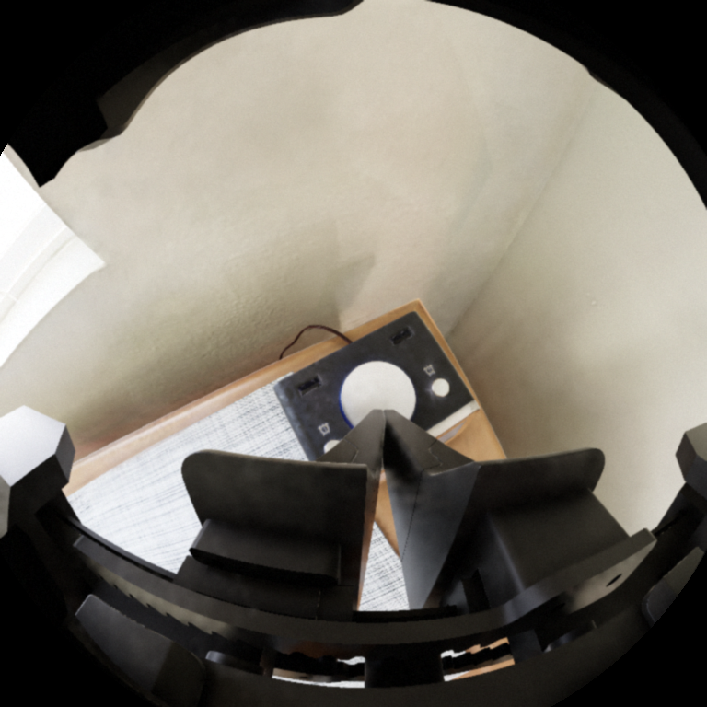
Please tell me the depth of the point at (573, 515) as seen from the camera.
It's 3 cm away.
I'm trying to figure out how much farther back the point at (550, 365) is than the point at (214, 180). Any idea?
Around 27 cm deeper.
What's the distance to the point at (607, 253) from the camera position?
Roughly 22 cm from the viewpoint.
